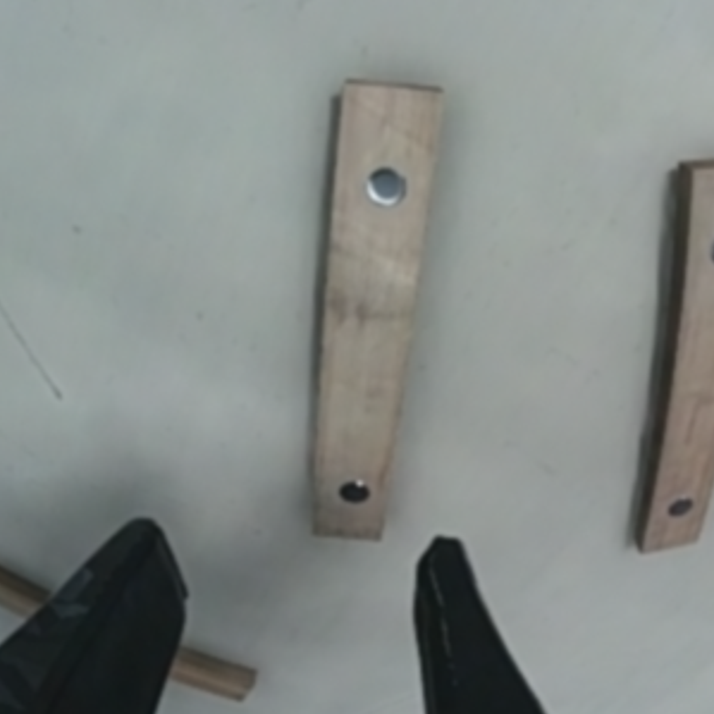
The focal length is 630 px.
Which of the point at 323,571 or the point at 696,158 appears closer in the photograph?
the point at 696,158

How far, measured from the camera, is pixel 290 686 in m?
0.218

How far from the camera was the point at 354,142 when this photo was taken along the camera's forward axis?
0.103 metres

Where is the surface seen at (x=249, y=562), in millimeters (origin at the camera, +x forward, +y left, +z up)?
(176, 31, -61)

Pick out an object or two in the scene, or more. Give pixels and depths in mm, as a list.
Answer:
- brown wooden stick (15, 600): 194 mm

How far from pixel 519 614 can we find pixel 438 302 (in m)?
0.116

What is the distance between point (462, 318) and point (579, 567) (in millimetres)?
94

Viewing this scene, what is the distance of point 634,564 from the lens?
6.78 inches

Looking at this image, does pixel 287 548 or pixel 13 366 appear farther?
pixel 287 548

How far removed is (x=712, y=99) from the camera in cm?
10.0

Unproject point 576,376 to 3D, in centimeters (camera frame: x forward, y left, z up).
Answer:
(13.6, -4.9, -0.5)

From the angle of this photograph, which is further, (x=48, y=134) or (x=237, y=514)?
(x=237, y=514)

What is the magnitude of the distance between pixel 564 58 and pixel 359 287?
0.058 metres

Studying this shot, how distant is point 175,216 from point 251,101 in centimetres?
2.9

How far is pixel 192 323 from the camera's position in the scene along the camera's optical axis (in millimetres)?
134

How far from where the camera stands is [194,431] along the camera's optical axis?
0.150m

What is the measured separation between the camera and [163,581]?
0.095 metres

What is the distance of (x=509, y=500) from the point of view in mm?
157
